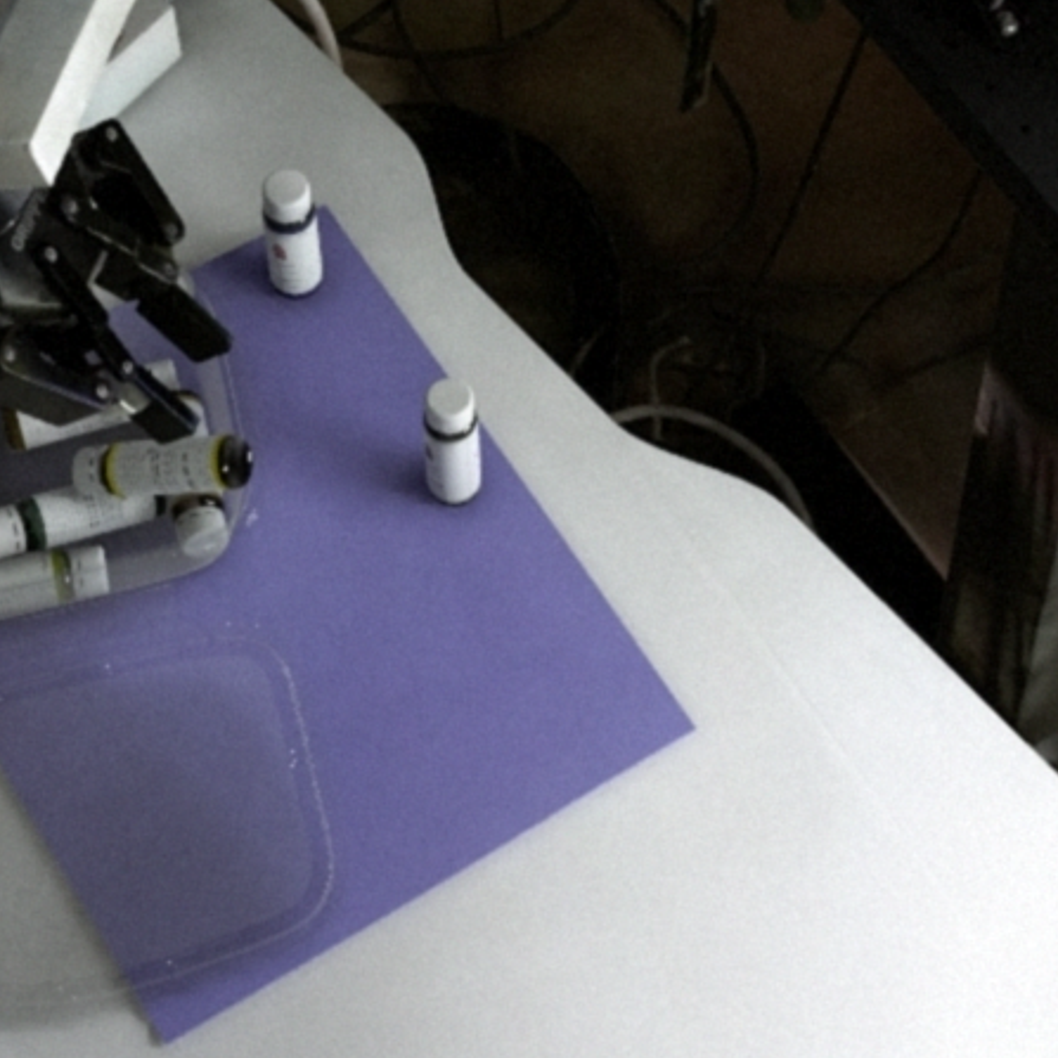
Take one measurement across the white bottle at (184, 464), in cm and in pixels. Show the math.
Real size: about 6.6 cm
Edges: (99, 470), (252, 460)
Size in the image = sqrt((252 - 99)^2 + (470 - 460)^2) = 153 px
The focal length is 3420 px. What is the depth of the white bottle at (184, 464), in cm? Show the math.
Depth = focal length * real size / size in the image = 3420 * 6.6 / 153 = 147.5 cm
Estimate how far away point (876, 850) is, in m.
1.477
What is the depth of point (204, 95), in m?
1.666
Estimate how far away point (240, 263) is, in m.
1.610
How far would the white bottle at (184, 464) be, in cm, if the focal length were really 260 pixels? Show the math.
Depth = focal length * real size / size in the image = 260 * 6.6 / 153 = 11.2 cm
